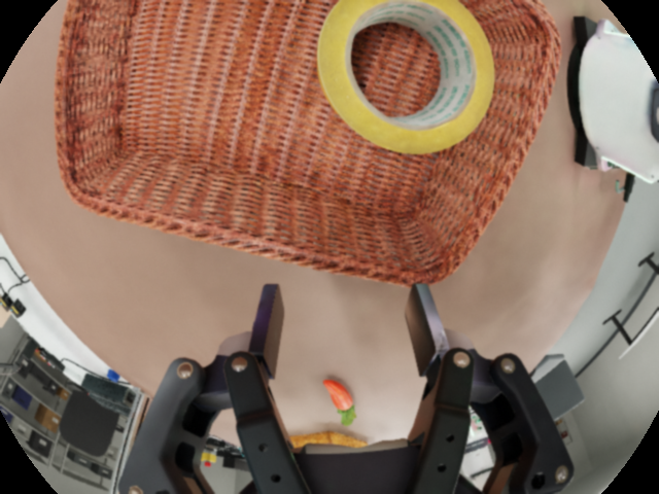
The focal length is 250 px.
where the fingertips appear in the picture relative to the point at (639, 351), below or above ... Above
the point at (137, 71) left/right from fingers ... Left 6.3 inches
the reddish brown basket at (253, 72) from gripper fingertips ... 6.3 inches
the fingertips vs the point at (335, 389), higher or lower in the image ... Higher
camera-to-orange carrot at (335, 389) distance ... 15.3 inches
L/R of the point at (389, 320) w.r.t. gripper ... Right
